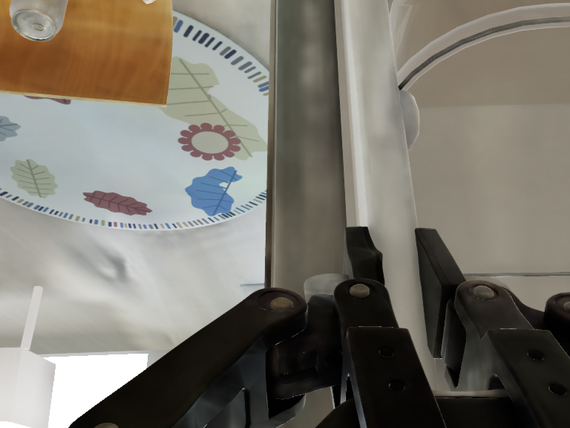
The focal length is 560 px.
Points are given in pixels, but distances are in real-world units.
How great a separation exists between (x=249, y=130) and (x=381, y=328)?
78.79 inches

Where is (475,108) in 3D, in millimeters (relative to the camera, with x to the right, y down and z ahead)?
(101, -56, 298)

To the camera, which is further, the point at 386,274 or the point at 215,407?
the point at 386,274

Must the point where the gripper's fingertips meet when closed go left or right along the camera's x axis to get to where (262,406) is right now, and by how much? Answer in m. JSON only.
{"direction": "left", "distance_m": 0.036}

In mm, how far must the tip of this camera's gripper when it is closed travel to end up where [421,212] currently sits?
103

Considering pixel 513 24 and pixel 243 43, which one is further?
pixel 243 43

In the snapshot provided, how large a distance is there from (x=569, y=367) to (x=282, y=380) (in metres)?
0.057

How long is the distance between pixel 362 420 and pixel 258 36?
1.694 metres

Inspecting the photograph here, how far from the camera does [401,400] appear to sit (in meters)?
0.087

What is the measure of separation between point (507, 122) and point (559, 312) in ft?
0.635

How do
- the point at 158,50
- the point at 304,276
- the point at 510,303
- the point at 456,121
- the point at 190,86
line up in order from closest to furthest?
1. the point at 510,303
2. the point at 304,276
3. the point at 456,121
4. the point at 158,50
5. the point at 190,86

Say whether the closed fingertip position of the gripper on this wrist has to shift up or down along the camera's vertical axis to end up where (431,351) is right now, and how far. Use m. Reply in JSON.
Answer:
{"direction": "down", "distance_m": 0.022}

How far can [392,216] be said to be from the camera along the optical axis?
0.167m

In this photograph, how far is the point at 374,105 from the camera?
0.188 metres

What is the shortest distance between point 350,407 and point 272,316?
2.8cm

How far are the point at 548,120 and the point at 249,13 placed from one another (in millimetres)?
1434

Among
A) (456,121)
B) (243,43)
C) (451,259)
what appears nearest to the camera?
(451,259)

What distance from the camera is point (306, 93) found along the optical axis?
0.243 metres

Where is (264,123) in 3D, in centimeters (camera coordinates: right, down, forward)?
(-7.4, -32.6, 203.9)

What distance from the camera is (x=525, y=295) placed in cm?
24.7

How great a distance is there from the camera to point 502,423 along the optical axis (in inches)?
3.64

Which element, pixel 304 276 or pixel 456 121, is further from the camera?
pixel 456 121

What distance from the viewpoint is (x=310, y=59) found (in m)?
0.253

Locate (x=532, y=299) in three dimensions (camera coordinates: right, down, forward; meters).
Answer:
(0.108, 0.037, 0.246)

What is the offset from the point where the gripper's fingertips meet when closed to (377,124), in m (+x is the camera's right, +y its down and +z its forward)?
(-0.001, -0.043, 0.010)

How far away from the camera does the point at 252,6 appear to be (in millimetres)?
1585

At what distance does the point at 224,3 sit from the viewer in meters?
1.576
